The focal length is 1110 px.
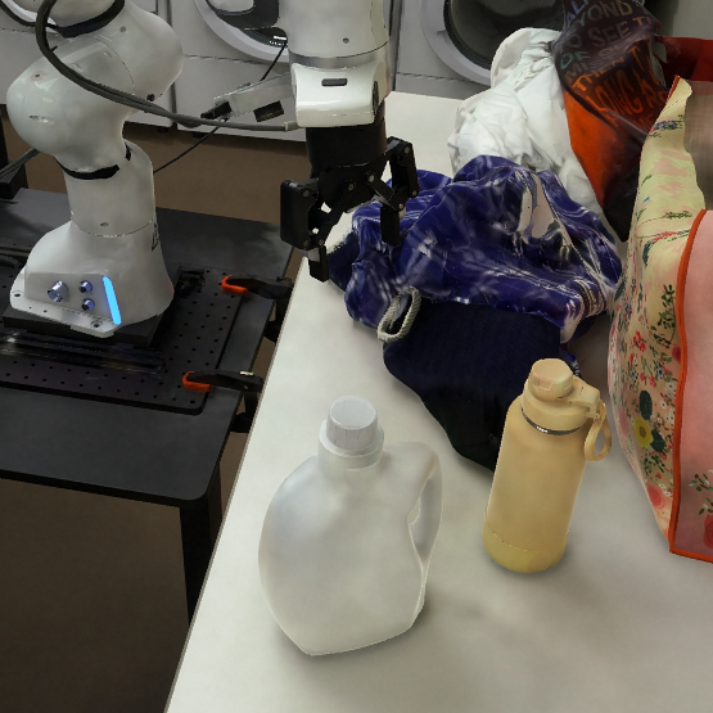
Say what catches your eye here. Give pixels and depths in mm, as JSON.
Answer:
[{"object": "black cloth", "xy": [473, 437], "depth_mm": 1335}, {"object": "dark navy cloth", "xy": [469, 366], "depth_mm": 1353}, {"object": "yellow water bottle", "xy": [562, 446], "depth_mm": 1094}, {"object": "printed bag", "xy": [609, 140], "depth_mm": 1553}, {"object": "translucent plastic jug", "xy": [324, 558], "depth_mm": 1001}]

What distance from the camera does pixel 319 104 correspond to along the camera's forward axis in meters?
0.90

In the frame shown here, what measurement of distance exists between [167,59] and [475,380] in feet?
1.79

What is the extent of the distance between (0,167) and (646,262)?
1.11m

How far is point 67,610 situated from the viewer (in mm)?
2254

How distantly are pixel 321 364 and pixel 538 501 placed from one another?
0.42 metres

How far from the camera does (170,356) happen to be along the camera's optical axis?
1534mm

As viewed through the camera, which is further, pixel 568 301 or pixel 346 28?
pixel 568 301

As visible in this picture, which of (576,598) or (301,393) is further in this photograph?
(301,393)

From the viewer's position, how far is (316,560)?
3.290 ft

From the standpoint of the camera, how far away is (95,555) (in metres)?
2.36

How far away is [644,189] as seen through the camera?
126.7cm

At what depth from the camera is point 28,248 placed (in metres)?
1.66

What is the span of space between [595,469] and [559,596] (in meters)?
0.20

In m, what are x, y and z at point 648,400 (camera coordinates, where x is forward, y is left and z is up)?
(1.228, -0.323, -0.048)

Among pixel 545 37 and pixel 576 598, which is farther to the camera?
pixel 545 37

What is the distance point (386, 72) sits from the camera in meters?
0.96

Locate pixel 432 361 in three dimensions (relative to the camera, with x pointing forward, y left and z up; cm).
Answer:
(138.6, -9.5, -0.6)
